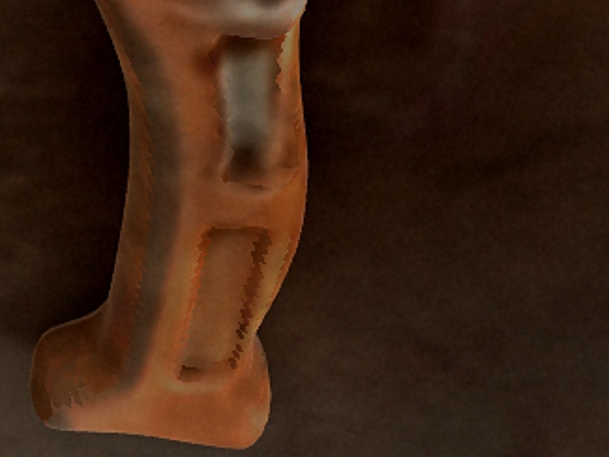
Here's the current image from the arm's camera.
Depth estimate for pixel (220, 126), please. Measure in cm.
27.4 centimetres

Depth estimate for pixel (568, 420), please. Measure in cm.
38.3 centimetres

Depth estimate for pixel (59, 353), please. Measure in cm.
34.0 centimetres

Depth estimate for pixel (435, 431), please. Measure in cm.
38.4 centimetres

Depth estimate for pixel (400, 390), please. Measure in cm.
37.1 centimetres

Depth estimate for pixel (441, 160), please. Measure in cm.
31.5 centimetres

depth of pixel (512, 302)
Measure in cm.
34.9 centimetres

